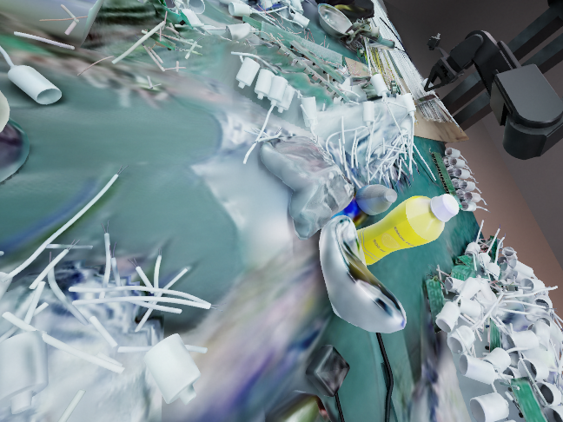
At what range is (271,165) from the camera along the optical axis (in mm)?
446

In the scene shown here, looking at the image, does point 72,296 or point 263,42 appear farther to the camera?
point 263,42

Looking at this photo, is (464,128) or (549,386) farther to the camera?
(464,128)

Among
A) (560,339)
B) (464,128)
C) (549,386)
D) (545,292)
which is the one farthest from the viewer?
(464,128)

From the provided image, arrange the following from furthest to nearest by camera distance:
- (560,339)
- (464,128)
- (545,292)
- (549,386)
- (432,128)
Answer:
(464,128)
(432,128)
(545,292)
(560,339)
(549,386)

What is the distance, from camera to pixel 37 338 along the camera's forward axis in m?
0.281

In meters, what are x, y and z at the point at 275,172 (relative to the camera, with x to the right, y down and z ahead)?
(0.002, -0.074, 0.452)

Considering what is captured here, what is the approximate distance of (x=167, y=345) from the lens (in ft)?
0.874

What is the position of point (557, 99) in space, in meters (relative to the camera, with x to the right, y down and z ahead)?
(0.517, -0.210, 0.356)

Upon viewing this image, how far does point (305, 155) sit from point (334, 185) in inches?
2.83

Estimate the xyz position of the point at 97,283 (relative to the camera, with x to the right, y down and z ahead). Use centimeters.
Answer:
(-17.4, 6.4, 34.1)

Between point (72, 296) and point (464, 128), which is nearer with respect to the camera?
point (72, 296)

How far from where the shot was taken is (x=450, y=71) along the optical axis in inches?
22.81

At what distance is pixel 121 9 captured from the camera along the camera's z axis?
416mm

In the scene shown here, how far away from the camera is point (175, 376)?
0.255m

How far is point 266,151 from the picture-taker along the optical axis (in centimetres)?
43.9

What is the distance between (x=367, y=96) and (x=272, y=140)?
0.267 metres

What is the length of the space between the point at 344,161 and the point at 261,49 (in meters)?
0.277

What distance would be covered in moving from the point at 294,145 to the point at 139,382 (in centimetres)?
34.5

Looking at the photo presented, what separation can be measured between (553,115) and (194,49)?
656 mm

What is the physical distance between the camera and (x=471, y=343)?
393 millimetres

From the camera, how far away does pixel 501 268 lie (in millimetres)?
562

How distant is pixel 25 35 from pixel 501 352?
31.51 inches
